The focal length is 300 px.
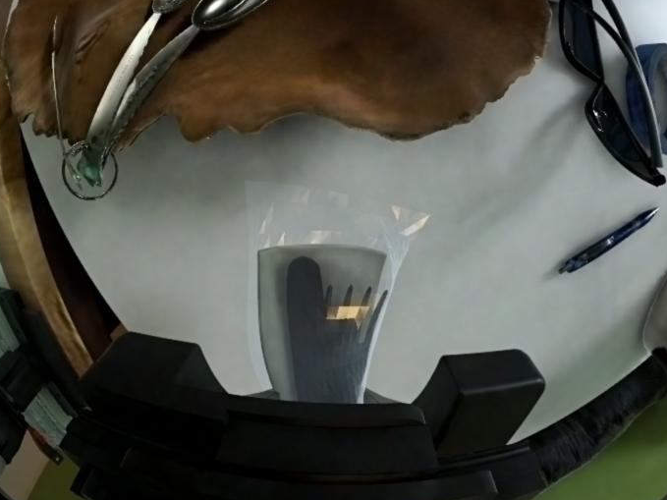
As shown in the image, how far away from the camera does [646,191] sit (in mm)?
155

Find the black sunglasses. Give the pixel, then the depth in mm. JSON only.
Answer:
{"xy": [582, 12], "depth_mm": 100}

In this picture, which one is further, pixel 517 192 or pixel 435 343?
pixel 435 343

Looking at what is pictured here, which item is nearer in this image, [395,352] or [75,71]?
[75,71]

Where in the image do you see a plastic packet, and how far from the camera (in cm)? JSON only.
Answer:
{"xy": [316, 275], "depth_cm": 9.5}

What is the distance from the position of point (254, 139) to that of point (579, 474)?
3.553 feet

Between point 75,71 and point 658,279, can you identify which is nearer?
point 75,71

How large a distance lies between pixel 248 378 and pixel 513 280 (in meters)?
0.22

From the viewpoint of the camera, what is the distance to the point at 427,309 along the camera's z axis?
199 mm

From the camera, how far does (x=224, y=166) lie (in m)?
0.16

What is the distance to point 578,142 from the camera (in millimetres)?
147

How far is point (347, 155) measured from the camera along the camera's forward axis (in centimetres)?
15.8

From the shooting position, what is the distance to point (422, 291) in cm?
19.3

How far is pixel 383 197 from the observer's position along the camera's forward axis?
16.7 centimetres

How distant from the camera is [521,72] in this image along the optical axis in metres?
0.09

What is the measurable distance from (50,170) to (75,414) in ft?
1.01

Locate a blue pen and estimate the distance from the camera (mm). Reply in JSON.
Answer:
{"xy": [595, 249], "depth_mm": 165}

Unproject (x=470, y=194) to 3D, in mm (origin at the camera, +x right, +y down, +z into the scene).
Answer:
(82, -33, 165)

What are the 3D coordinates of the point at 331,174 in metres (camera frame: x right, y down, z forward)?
(-0.001, -0.042, 0.162)

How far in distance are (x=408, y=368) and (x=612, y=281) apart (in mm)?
213
